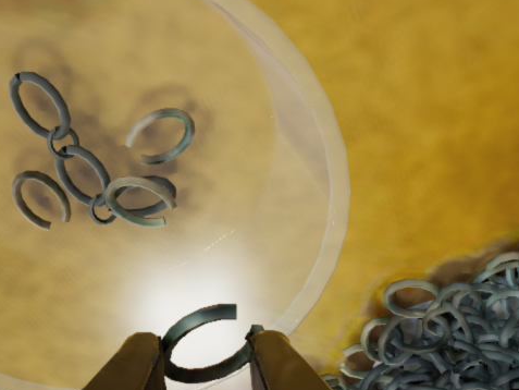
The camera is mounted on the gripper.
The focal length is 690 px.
vertical aim offset for the linked grey metal rings @ [56, 97], gripper frame (inches; positive means down) = -0.9
the linked grey metal rings @ [56, 97] depth along approach from the fingertips (inches) = 2.9
TCP lateral offset to the linked grey metal rings @ [56, 97] (inches; positive means right) = -1.5
